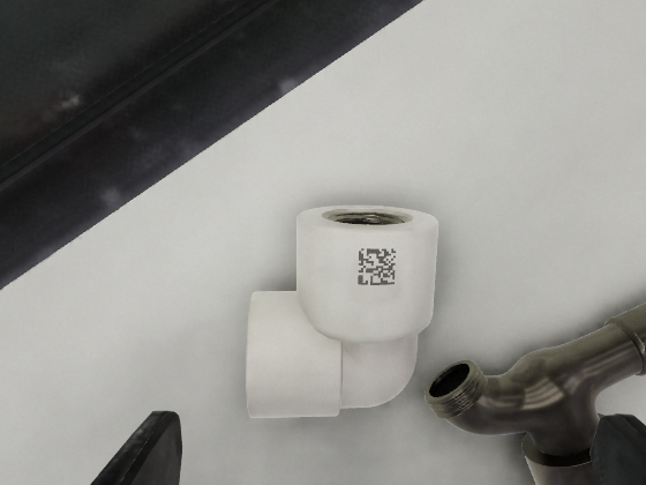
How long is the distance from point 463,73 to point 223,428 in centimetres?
13.2

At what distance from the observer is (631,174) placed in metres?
0.16

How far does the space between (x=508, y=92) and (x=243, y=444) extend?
0.14 meters

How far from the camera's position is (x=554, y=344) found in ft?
0.54

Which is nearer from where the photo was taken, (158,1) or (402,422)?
(158,1)

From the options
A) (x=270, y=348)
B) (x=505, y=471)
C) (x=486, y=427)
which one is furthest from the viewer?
(x=505, y=471)

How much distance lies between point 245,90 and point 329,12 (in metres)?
0.04

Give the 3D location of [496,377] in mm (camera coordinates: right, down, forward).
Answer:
(54, 42, 152)

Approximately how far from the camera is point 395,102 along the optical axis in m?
0.15

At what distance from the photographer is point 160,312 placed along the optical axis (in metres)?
0.15

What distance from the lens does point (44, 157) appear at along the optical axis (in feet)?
0.49

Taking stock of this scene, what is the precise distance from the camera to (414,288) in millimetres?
119

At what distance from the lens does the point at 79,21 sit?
13.8 cm

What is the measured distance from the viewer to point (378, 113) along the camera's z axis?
14.7 cm

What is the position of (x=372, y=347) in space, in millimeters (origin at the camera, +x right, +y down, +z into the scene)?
(12, 26, 123)

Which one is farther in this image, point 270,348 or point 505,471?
point 505,471

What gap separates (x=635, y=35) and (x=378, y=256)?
11.5cm
